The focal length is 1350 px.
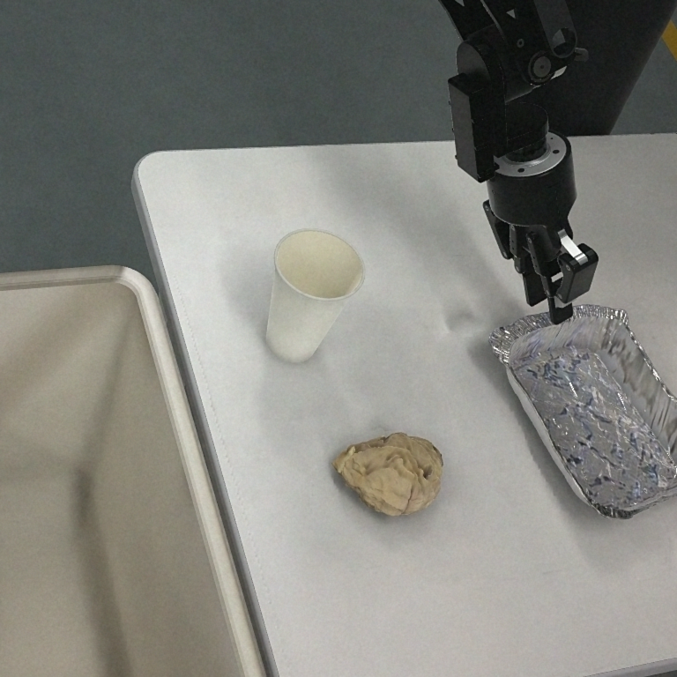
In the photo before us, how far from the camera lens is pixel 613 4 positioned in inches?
54.29

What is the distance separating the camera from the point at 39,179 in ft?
7.41

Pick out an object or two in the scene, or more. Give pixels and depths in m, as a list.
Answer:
- crumpled beige paper (382, 461): 1.104 m
- silver foil tray (617, 401): 1.265 m
- white paper cup (300, 294): 1.109 m

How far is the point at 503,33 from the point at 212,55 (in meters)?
1.61

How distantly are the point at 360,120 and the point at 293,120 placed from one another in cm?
13.4

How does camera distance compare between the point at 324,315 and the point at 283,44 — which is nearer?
the point at 324,315

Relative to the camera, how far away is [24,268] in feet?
7.01

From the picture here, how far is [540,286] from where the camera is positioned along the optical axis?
4.097ft

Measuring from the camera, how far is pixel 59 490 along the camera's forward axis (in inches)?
54.57

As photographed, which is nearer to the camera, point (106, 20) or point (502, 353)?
point (502, 353)

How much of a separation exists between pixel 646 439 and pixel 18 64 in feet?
5.11

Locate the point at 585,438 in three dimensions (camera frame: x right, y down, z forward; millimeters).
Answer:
(225, 91, 1227)

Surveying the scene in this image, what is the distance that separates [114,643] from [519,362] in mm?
477

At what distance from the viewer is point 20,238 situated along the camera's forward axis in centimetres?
217.2

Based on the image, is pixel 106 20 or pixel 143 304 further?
pixel 106 20

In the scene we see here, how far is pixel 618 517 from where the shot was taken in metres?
1.13

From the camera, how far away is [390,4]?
2.79 metres

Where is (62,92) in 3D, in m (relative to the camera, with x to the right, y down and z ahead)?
(-0.491, -0.436, 2.394)
